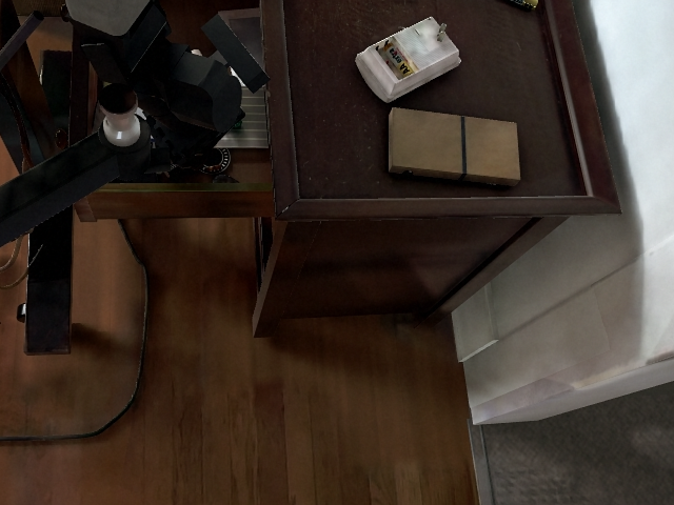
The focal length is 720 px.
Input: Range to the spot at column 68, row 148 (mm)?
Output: 330 millimetres
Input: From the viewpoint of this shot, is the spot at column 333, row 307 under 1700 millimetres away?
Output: yes
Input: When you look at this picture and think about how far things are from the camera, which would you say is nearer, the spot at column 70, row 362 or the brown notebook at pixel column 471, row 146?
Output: the brown notebook at pixel column 471, row 146
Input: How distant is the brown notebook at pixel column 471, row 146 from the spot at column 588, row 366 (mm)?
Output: 382 millimetres
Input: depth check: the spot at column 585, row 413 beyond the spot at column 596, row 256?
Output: yes
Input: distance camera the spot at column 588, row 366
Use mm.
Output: 1023 millimetres
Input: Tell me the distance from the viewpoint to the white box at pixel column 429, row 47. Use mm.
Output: 893 millimetres
